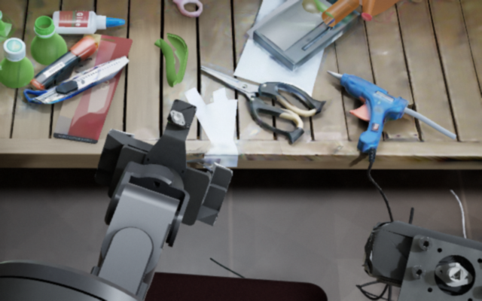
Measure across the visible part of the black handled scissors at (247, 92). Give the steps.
Real size ≈ 16.4 cm
Edge pixels: (200, 69), (300, 118)
Size in pixels = √((300 - 200)² + (118 - 69)²) = 111 px
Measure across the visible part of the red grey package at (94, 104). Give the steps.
Real size ≈ 5.5 cm
Edge pixels: (72, 97), (109, 109)
Size in pixels = √((109 - 72)² + (109 - 97)²) = 39 px
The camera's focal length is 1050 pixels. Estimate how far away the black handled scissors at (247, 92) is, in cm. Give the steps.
Distance from the camera = focal length × real size / size in pixels = 1050 × 16.4 / 111 = 155.1 cm
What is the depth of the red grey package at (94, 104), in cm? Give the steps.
Distance from the camera = focal length × real size / size in pixels = 1050 × 5.5 / 39 = 148.1 cm
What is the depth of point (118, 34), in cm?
155.2
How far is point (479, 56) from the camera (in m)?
1.58
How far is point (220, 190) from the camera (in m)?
1.18
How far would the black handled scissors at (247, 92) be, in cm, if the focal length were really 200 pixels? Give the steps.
Distance from the camera = focal length × real size / size in pixels = 200 × 16.4 / 111 = 29.5 cm
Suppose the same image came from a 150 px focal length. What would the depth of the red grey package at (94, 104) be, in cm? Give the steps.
Distance from the camera = focal length × real size / size in pixels = 150 × 5.5 / 39 = 21.2 cm
